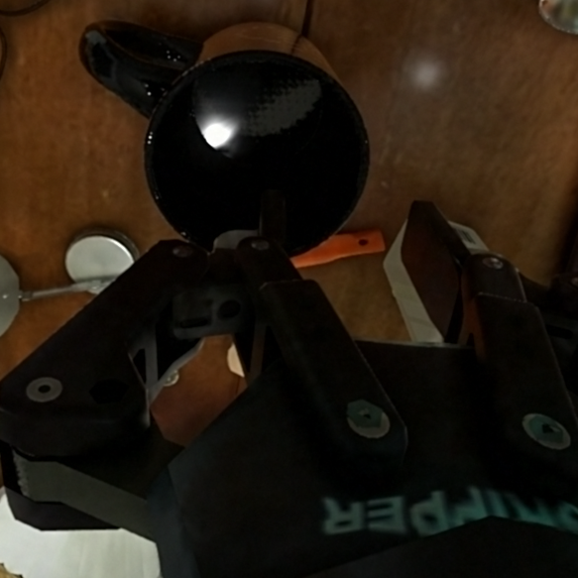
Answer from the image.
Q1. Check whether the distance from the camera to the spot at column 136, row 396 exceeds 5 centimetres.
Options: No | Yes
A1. Yes

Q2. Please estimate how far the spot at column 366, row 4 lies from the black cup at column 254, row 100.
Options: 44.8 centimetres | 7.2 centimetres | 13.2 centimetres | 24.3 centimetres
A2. 7.2 centimetres

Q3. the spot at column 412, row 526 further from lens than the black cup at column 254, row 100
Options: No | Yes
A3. No

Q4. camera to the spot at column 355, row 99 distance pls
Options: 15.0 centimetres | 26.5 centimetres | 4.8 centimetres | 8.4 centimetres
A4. 26.5 centimetres

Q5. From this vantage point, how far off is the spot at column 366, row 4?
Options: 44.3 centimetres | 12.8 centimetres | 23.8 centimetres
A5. 23.8 centimetres

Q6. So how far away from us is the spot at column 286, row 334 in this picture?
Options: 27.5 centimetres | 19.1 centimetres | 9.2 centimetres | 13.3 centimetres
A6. 9.2 centimetres

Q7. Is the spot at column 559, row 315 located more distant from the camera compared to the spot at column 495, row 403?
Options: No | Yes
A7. Yes

